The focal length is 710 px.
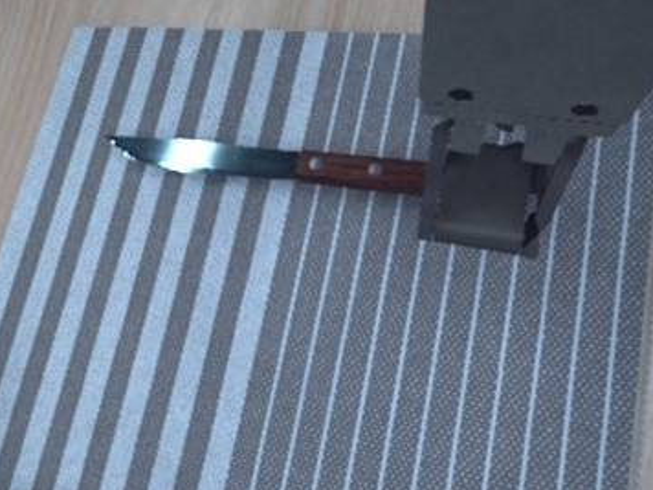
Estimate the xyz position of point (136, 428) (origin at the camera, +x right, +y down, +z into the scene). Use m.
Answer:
(-0.085, 0.082, 0.311)

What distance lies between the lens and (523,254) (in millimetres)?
206

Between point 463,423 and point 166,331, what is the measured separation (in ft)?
0.445

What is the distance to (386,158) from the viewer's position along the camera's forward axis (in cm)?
31.4

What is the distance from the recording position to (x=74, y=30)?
39.2cm

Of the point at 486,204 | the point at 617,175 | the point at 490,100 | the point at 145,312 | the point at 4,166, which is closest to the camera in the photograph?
the point at 490,100

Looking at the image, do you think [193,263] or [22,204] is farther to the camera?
[22,204]

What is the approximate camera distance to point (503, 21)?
0.119 metres

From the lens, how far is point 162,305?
0.327 metres

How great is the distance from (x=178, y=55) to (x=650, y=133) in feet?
0.741

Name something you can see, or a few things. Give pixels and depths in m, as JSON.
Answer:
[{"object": "knife", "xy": [266, 167], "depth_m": 0.330}]

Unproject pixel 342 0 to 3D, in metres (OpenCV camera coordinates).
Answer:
(0.007, -0.124, 0.361)

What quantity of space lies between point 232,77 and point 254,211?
76 mm

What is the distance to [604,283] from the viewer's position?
29.1 centimetres

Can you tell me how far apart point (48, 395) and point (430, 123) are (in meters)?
0.218

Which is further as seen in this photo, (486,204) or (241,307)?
(241,307)

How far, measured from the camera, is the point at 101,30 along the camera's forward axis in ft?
1.270

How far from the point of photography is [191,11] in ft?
1.247
